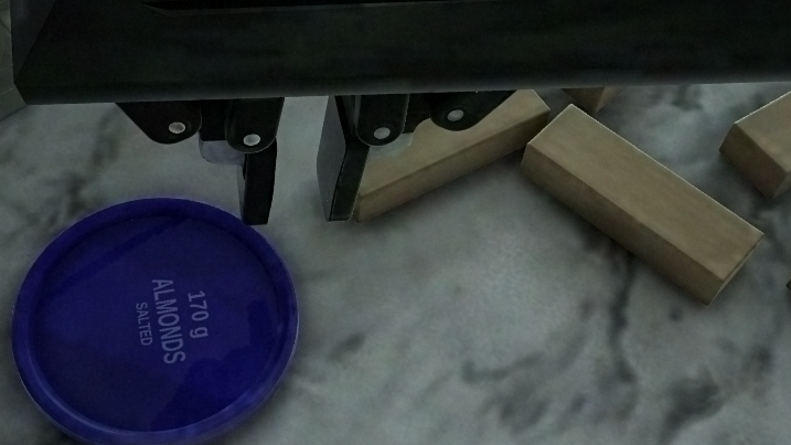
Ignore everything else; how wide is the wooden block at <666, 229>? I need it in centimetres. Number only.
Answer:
2.9
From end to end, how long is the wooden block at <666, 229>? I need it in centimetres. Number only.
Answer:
7.6
